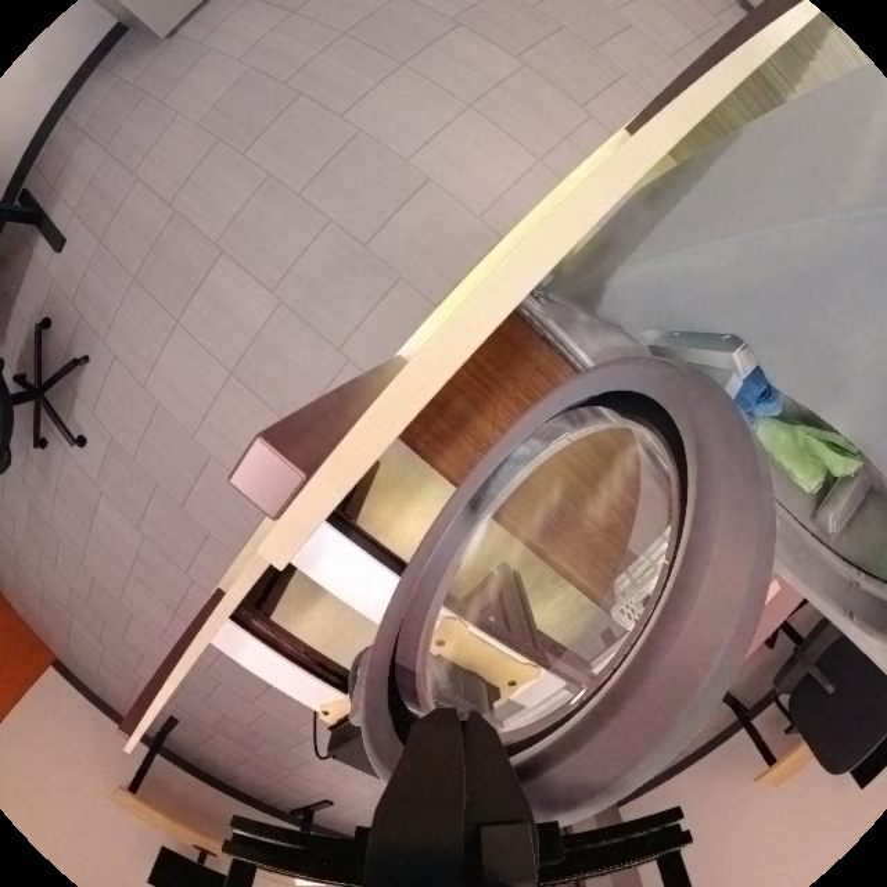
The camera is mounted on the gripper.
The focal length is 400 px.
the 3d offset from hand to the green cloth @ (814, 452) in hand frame Right 11.7 inches, up 1.0 inches, forward 5.8 inches
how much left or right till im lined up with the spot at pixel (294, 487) Left 1.7 inches
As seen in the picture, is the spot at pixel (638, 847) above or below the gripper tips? Below
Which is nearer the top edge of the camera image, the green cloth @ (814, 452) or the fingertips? The green cloth @ (814, 452)
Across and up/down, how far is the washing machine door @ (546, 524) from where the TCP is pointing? Right 1.9 inches, up 0.2 inches
